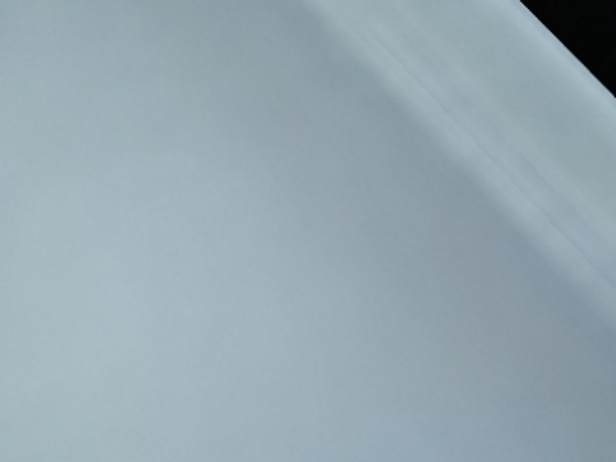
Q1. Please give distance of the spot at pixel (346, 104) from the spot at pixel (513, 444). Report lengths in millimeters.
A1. Best guess: 49 millimeters.

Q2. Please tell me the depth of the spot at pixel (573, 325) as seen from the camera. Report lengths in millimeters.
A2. About 347 millimeters.

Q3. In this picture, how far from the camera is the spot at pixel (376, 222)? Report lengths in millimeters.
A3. 354 millimeters or so.

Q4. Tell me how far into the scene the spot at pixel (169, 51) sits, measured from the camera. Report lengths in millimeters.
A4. 365 millimeters from the camera.

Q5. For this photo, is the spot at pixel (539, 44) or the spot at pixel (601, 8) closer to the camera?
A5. The spot at pixel (539, 44) is closer.

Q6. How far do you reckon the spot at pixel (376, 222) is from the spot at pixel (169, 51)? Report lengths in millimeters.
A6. Close to 35 millimeters.

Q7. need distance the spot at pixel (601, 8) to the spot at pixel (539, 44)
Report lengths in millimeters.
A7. The distance is about 194 millimeters.

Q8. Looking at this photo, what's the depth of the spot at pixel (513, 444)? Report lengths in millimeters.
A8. Looks like 342 millimeters.

